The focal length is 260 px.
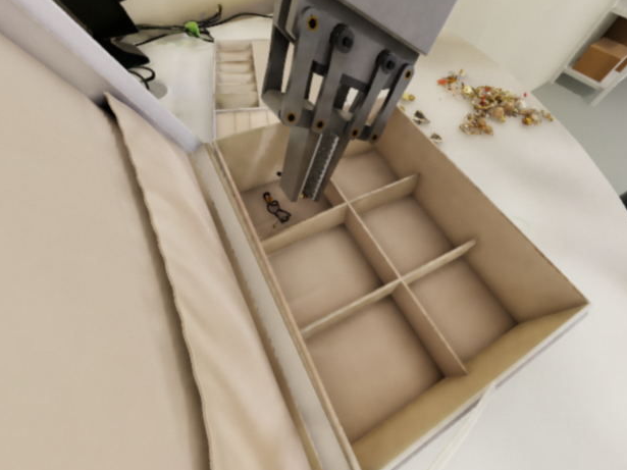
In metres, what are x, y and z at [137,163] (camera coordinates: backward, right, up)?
(-0.134, -0.084, 0.035)

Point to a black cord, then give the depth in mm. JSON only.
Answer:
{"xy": [191, 29], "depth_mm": 377}

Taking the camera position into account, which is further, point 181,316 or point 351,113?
point 351,113

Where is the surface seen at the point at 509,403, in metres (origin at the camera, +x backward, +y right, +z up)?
(-0.170, 0.140, -0.119)

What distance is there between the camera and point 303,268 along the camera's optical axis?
215 mm

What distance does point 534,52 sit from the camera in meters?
1.24

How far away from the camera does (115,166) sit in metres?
0.14

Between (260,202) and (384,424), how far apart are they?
0.20 meters

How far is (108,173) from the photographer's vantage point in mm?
128

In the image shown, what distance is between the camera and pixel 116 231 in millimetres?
111

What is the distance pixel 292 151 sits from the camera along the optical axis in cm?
18.5

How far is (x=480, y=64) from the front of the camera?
0.40 meters

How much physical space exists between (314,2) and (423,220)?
7.29 inches

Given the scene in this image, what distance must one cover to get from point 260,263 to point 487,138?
33.1 cm

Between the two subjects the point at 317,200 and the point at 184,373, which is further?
the point at 317,200

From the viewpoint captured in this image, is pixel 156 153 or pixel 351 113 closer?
pixel 156 153

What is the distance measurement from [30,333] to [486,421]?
23.4 cm

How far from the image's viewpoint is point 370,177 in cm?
26.4
